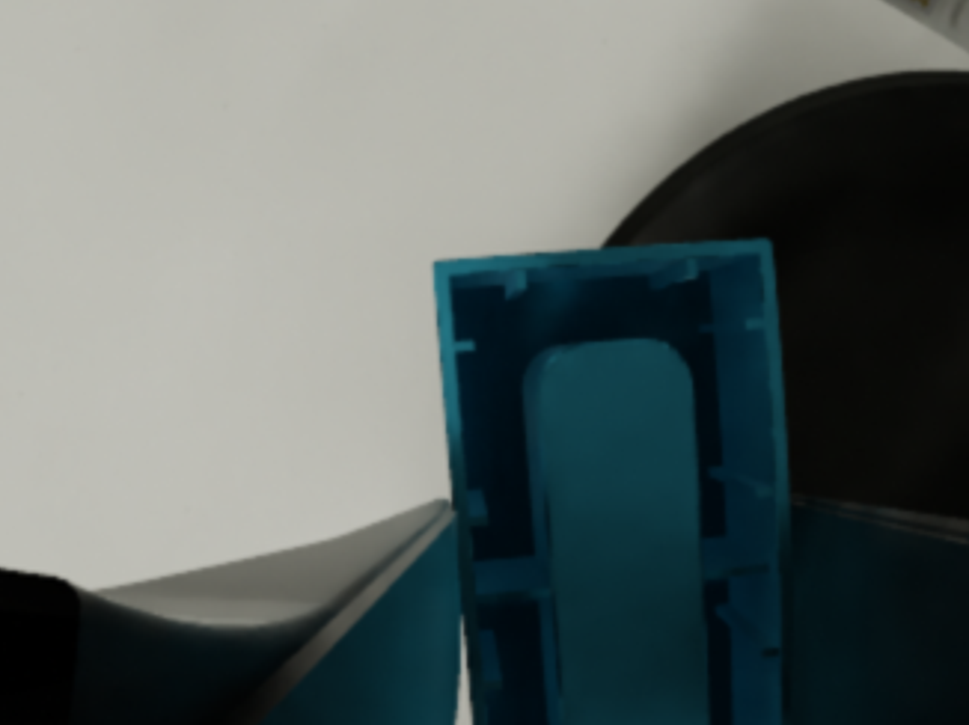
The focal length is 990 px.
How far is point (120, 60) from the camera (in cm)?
22.0
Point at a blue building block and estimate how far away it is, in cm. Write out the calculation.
Position in the image: (554, 381)
Edges: (457, 581), (790, 556)
Size in pixels = √((790 - 457)² + (581 - 556)²) = 334 px
Actual size ≈ 3.1 cm
Distance = focal length · actual size / size in pixels = 990 · 3.1 / 334 = 9.2 cm
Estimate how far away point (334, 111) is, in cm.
21.7
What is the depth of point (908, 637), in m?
0.065
